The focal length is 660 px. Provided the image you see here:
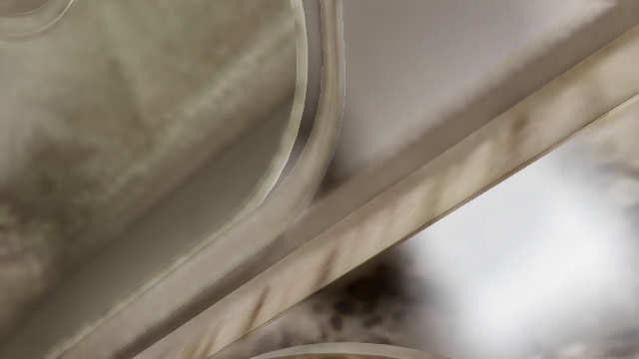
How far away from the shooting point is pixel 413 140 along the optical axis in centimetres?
17.0

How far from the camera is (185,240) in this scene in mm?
230

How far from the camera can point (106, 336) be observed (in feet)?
0.750

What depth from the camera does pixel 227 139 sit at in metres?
0.355

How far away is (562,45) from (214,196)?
15.1cm

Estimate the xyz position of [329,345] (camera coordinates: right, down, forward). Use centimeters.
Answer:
(0.1, 2.3, 9.0)

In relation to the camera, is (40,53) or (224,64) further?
(40,53)

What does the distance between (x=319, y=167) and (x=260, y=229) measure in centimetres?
3.0

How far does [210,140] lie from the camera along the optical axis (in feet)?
1.198

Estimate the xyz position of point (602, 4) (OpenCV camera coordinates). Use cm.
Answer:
(6.3, -3.9, 14.8)

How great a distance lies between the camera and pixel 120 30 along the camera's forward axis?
0.372 metres

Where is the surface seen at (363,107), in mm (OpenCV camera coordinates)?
(11, -18, 169)

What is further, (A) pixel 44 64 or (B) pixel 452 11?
(A) pixel 44 64

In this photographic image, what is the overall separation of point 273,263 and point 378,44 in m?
0.072

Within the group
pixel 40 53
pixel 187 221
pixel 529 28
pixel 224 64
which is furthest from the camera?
pixel 40 53

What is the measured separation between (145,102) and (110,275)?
0.413 ft

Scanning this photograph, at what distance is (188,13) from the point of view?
35.7cm

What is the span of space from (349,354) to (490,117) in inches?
3.83

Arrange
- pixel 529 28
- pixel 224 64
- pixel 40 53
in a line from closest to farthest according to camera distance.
pixel 529 28, pixel 224 64, pixel 40 53

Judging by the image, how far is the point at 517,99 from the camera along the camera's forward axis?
160 mm

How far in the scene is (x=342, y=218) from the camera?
183mm

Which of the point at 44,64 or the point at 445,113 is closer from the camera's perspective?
the point at 445,113

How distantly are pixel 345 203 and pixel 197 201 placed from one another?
0.117 metres
